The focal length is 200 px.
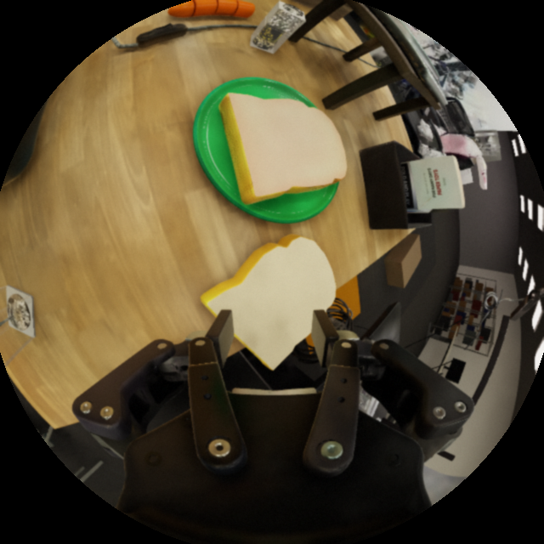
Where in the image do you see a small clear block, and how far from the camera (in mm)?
(274, 50), 144 mm

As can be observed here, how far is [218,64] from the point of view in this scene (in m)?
0.126

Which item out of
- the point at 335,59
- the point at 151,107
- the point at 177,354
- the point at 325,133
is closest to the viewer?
the point at 177,354

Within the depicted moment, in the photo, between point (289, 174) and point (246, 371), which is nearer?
point (289, 174)

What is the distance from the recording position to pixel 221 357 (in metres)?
0.095

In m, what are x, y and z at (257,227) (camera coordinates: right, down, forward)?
(-0.014, -0.043, 0.186)

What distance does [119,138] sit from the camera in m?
0.105

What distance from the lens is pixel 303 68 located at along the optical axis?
0.587ft

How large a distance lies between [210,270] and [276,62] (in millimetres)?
296

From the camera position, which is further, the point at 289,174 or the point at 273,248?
the point at 273,248

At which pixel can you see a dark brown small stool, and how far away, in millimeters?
[347,93], 166 millimeters

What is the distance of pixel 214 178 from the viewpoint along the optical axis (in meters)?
0.144

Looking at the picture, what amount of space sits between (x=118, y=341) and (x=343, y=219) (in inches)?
11.66

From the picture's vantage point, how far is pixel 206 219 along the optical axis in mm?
161

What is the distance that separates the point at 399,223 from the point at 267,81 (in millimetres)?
252

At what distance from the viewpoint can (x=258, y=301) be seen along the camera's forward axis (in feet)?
0.585

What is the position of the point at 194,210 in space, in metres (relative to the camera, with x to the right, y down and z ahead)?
(-0.067, -0.053, 0.154)

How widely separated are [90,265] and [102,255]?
15mm

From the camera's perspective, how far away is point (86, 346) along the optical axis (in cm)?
11.3

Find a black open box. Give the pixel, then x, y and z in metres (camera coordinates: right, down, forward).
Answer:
[377, 191], at (0.159, -0.121, 0.247)
